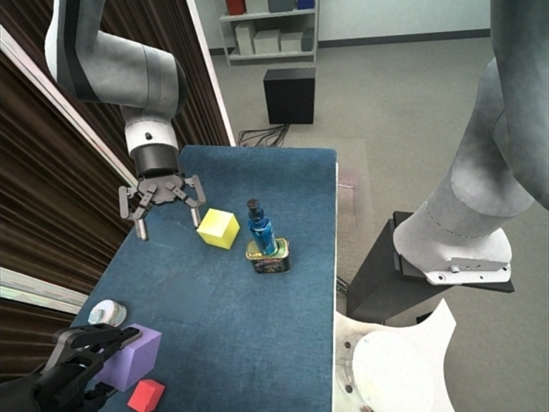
For the yellow cube at (224, 224), the width is ten centimetres.
The estimated distance from the blue bottle at (267, 241) to the yellow cube at (224, 224) is seventeen centimetres.
The distance from the camera to the pinkish-red cube at (141, 399) is thirty-seven centimetres.
Seen from the camera, of the yellow cube at (224, 224) and the blue bottle at (267, 241) the further one is the yellow cube.
